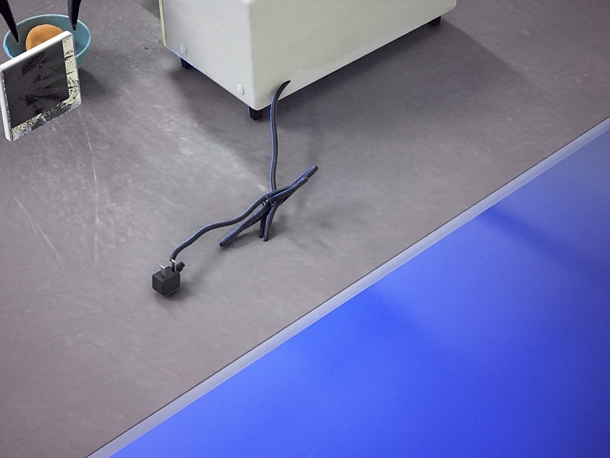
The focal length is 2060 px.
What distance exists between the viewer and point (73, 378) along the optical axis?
2386mm

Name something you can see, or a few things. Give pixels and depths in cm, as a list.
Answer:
- black power cord [161, 281]: 246.6 cm

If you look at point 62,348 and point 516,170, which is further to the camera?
point 516,170

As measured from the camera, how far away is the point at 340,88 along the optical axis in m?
2.783

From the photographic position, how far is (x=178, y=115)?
9.018 ft

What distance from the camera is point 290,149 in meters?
2.689

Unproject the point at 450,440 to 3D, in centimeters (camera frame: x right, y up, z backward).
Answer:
(23.4, -33.9, -330.9)

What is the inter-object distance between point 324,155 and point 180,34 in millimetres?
268

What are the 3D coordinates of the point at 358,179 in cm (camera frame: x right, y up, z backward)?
(6.9, 6.3, -263.9)

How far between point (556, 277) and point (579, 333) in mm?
142

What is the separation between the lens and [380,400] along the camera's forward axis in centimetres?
338.0

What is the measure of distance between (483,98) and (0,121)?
0.648 meters

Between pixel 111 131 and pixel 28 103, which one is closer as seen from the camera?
pixel 28 103

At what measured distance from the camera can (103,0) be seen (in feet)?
9.689

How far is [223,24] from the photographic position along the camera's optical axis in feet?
8.718

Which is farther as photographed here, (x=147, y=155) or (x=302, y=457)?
(x=302, y=457)

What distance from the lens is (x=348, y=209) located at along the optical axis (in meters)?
2.596

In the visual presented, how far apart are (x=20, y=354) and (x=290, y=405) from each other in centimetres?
101.7
